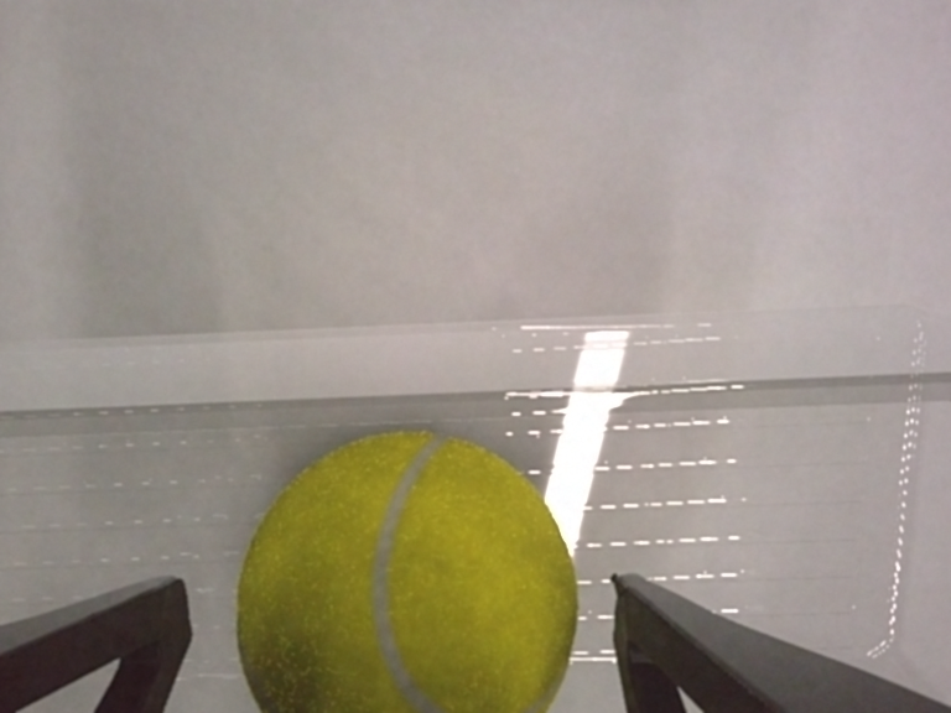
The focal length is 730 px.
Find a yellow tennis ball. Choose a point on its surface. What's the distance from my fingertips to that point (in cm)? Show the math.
Where the fingertips would meet: at (402, 602), depth ~ 13.8 cm
Yellow tennis ball: at (436, 584), depth ~ 11.5 cm
Forward = object depth - fingertip depth = 11.5 - 13.8 = -2.3 cm
Right of the fingertips ~ 0.8 cm
Down from the fingertips ~ -1.1 cm
Straight-line distance = sqrt(forward**2 + right**2 + down**2) = sqrt((-2.3)**2 + 0.8**2 + (-1.1)**2) = 2.7 cm
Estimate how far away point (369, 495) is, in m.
0.12
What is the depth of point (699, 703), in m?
0.09
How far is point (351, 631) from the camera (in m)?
0.11
